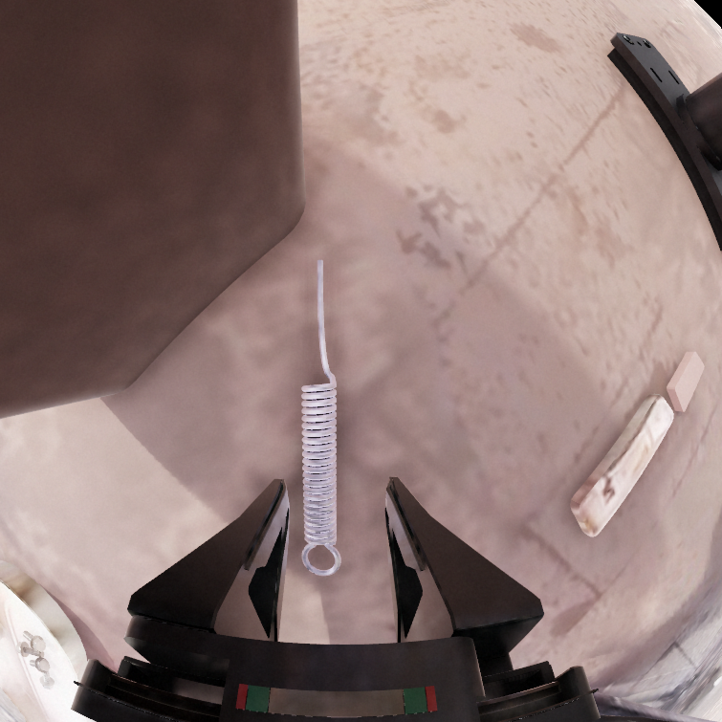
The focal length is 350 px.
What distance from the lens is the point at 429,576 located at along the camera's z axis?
71 mm

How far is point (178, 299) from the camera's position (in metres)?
0.106

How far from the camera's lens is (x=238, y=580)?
0.067m

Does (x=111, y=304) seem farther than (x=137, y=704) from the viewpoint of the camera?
Yes

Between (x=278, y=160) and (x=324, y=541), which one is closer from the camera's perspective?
(x=278, y=160)

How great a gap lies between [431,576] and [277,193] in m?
0.112

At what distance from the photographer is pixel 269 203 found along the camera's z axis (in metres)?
0.099

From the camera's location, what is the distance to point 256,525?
0.090 meters

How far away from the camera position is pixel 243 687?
0.127 feet

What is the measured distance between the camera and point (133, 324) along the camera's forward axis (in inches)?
3.63

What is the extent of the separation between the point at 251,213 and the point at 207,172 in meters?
0.033

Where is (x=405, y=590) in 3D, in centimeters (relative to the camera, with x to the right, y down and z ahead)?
(1.6, 7.7, 10.2)

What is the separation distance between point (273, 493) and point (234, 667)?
7.1cm

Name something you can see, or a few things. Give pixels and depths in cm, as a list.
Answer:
- shiny whitish bar (618,474): 14.3 cm
- small pink block (691,370): 15.2 cm

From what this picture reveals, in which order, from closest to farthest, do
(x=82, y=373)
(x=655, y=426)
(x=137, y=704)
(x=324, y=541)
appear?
(x=137, y=704) → (x=82, y=373) → (x=324, y=541) → (x=655, y=426)

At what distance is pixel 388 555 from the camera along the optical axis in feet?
0.383

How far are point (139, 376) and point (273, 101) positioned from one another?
120 millimetres

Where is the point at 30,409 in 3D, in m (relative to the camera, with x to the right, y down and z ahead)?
(-0.097, 0.013, 0.071)
